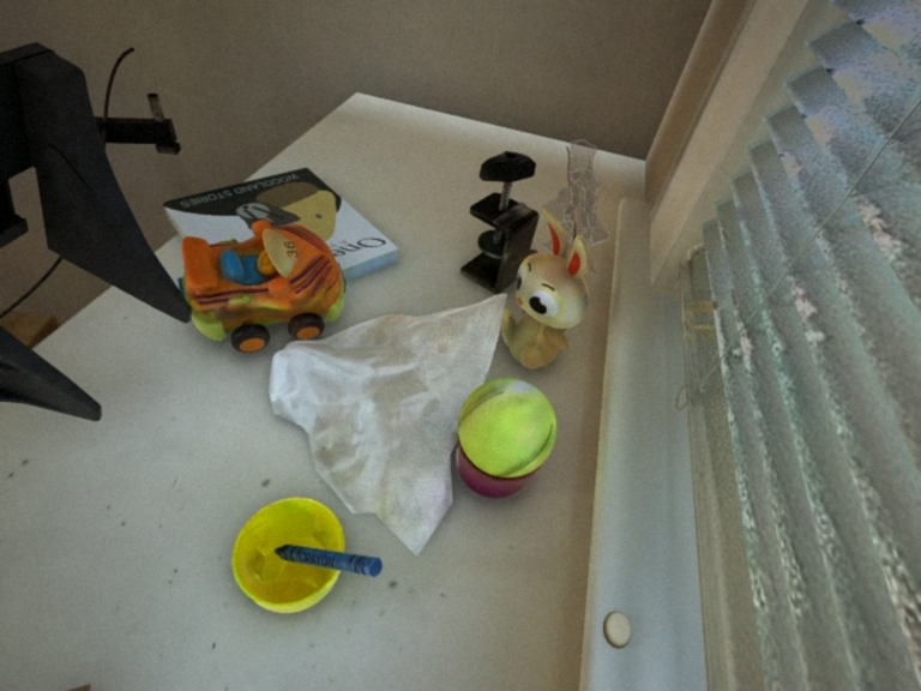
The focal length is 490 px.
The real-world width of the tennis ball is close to 6 centimetres.
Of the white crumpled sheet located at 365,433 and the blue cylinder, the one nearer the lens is the blue cylinder.
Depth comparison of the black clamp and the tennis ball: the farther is the black clamp.
